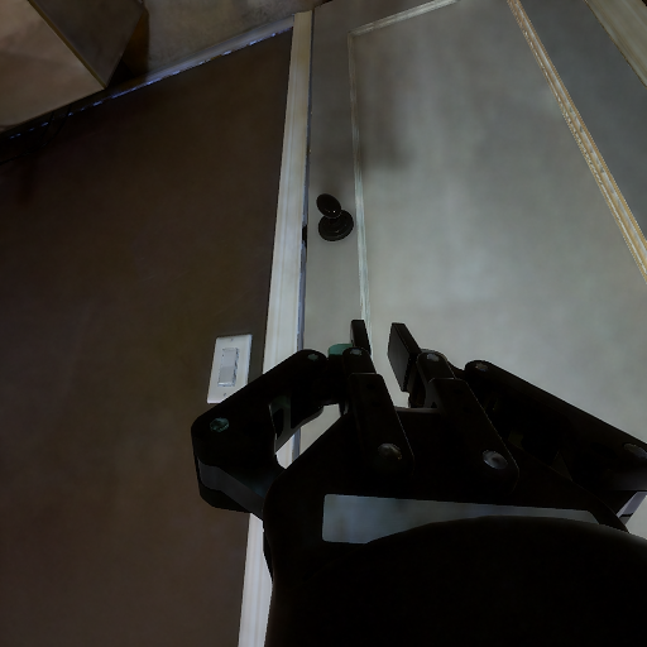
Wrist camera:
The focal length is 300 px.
Input: Tell me the distance between the camera and point 362,512. Answer in cm.
Output: about 6 cm
Input: How far is point 547,305 from me, looking through this camera, in cm?
Output: about 43 cm
Input: So is point 411,225 further from the camera than 33 cm, would you say? (yes/no)
Output: yes
